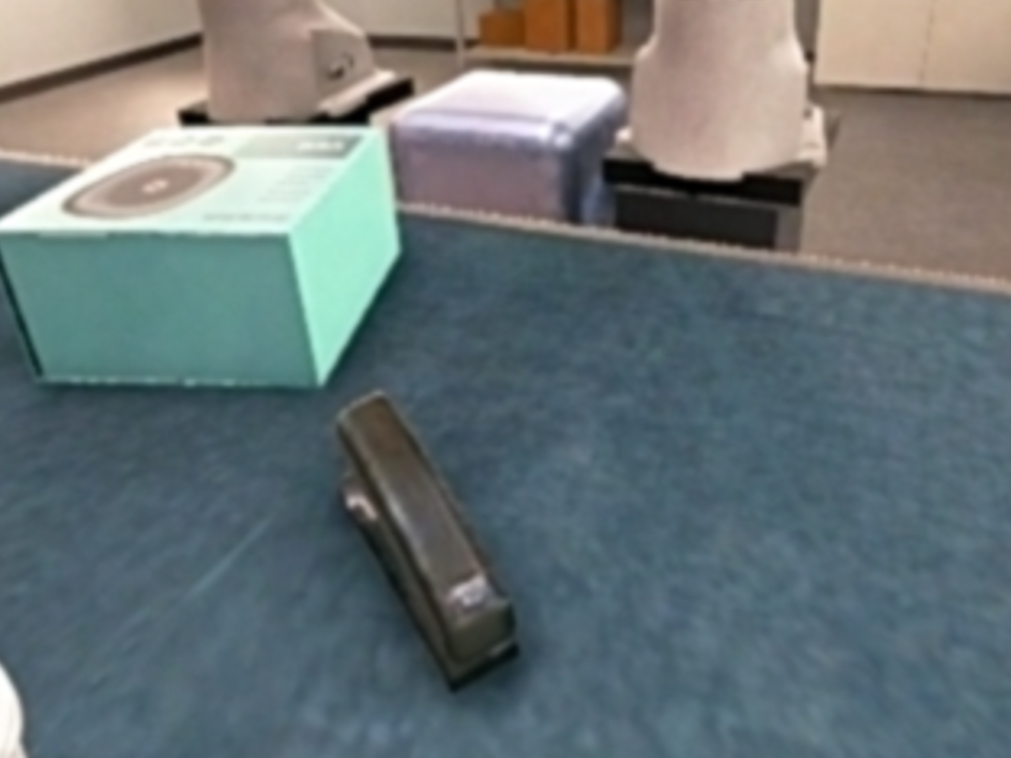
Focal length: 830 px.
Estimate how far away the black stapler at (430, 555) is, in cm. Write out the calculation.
Real size ~ 11.6 cm
Edge pixels: (345, 408), (496, 670)
Apparent size = sqrt((496 - 345)**2 + (670 - 408)**2) = 302 px
Distance = focal length * real size / apparent size = 830 * 11.6 / 302 = 31.9 cm
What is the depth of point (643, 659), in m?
0.296
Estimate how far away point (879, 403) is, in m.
0.425
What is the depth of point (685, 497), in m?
0.368
